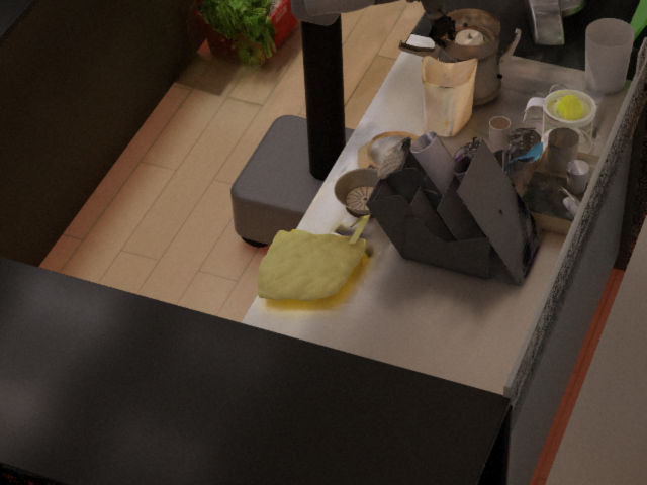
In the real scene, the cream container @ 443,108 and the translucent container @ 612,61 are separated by 55 cm, point to point.
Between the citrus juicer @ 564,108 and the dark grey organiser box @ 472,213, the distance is 60 cm.
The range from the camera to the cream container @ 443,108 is 478 cm.
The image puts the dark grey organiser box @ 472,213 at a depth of 429 cm.
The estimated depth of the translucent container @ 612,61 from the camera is 488 cm.
